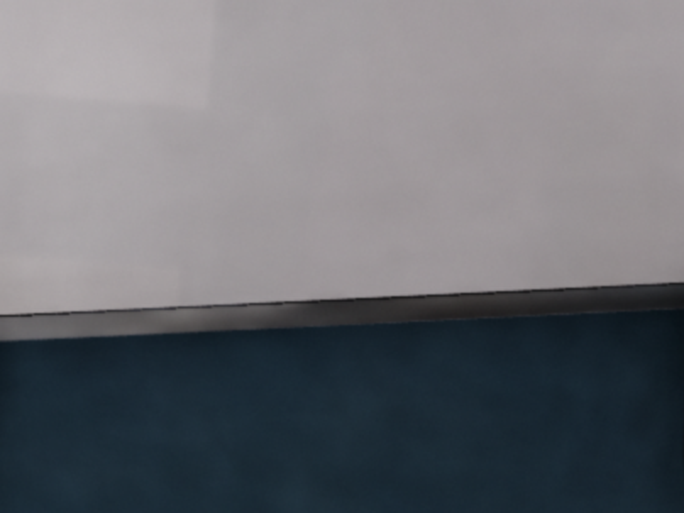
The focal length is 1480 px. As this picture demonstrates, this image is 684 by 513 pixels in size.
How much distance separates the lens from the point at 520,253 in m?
0.142

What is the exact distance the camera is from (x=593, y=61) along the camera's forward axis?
0.133 metres

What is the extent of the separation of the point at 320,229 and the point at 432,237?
0.035 feet

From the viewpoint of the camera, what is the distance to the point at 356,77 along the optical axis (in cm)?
13.3

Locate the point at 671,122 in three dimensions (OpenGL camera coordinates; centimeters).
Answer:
(3.0, 1.2, -13.6)

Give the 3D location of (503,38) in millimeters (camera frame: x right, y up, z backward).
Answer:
(14, 19, -132)

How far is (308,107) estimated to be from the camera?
134mm

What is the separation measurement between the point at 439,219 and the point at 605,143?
0.017 metres

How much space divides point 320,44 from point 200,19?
1.1cm

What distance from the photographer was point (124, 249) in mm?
140

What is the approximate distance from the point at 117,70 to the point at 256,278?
25mm

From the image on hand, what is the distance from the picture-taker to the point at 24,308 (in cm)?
14.2

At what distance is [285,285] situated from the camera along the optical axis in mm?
143

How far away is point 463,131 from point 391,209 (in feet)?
0.033

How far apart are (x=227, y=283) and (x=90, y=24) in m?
0.029

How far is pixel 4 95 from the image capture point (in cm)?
13.2

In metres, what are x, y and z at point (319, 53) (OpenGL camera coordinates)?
(-0.002, 0.018, -0.131)

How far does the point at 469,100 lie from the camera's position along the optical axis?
134 mm
